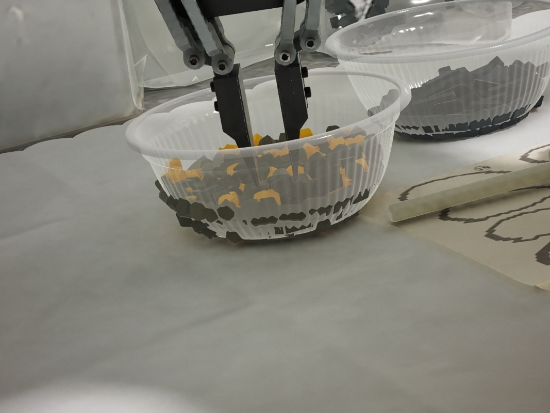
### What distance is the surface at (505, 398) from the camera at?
51.4 centimeters

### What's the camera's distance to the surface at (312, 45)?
65.6 centimeters

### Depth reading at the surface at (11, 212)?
82.9 centimeters

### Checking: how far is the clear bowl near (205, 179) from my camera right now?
68.7 centimeters

